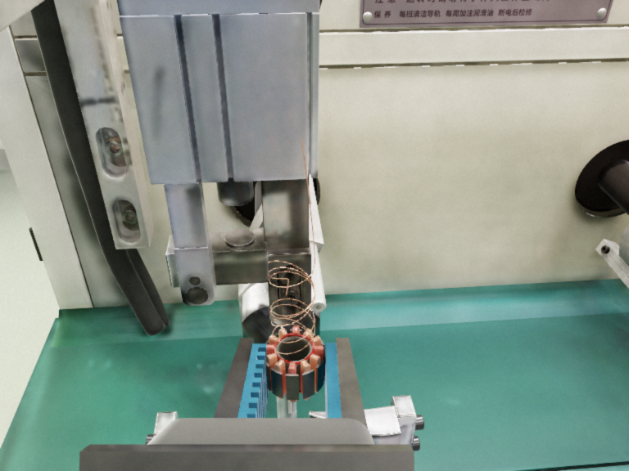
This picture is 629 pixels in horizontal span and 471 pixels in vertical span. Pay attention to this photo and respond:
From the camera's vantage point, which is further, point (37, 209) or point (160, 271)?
point (160, 271)

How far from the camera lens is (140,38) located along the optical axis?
130 millimetres

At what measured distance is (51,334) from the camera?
0.45 m

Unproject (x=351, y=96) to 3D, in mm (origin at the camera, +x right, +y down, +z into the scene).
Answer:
(25, -94, 374)

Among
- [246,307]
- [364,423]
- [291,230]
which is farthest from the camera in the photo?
[246,307]

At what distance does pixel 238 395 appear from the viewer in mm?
128

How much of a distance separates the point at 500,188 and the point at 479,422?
0.17 m

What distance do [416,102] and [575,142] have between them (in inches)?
5.06

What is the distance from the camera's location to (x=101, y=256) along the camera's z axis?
0.43 m

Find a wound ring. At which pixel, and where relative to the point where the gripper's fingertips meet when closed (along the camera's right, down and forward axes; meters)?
(301, 362), offset (0.002, -0.003, -0.009)

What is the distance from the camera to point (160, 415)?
0.23 meters

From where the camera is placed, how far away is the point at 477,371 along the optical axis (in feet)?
1.36

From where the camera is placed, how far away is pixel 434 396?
39.6 cm

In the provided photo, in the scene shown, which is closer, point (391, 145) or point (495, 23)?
point (495, 23)

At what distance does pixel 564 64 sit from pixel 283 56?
30.6cm

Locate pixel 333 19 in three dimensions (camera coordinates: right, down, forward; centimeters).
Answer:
(1.2, -13.5, 34.4)

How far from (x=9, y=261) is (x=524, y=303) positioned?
5.439ft

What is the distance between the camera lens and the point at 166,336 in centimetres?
44.4
